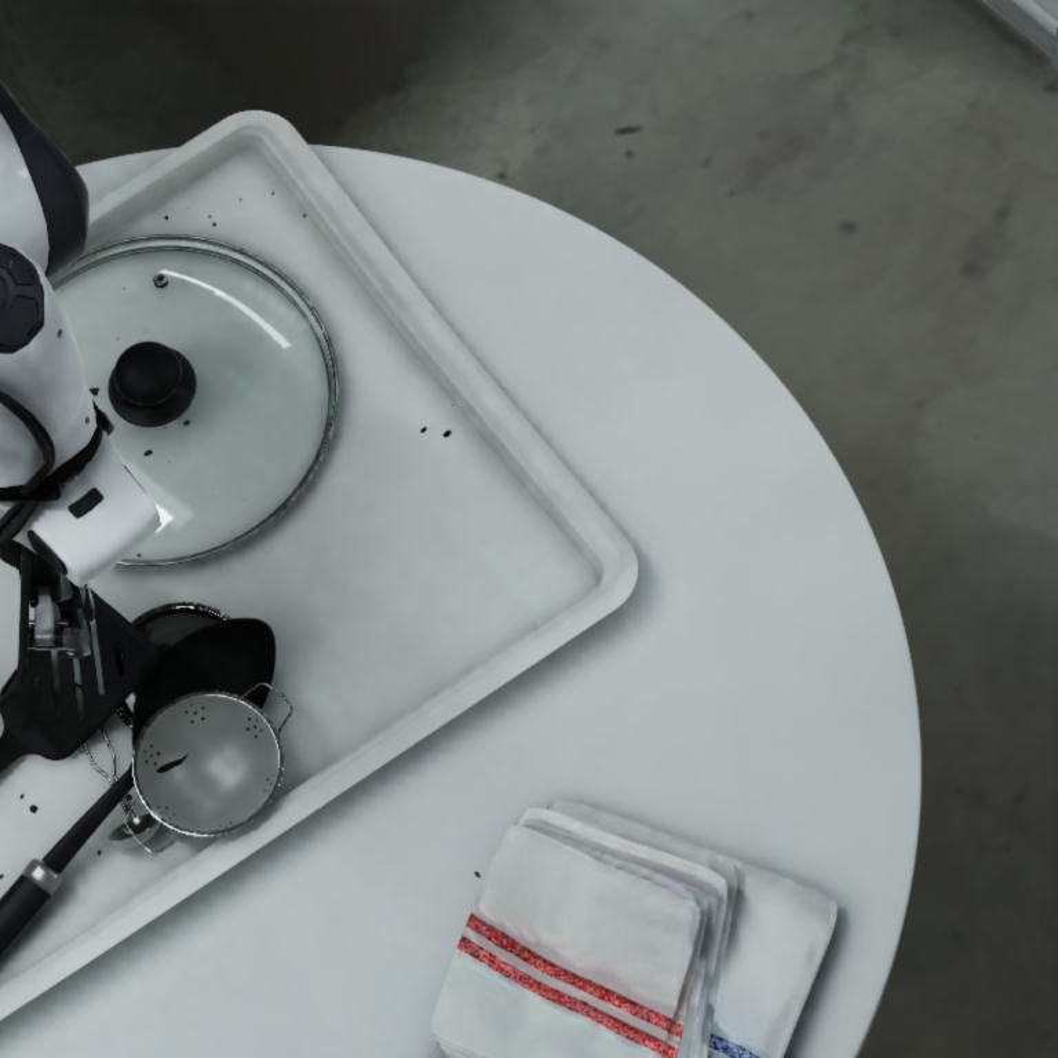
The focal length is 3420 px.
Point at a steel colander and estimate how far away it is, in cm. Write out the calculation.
Position in the image: (219, 794)
Edge pixels: (187, 694), (228, 833)
Span in the image = sqrt((228 - 187)^2 + (833 - 694)^2) = 145 px
Physical span: about 9.7 cm
Distance = focal length * physical span / span in the image = 3420 * 9.7 / 145 = 228.8 cm
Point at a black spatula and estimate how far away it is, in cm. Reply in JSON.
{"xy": [25, 710], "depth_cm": 225.1}
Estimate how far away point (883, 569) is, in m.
2.250
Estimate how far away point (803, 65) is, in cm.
321.1
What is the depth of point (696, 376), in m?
2.315
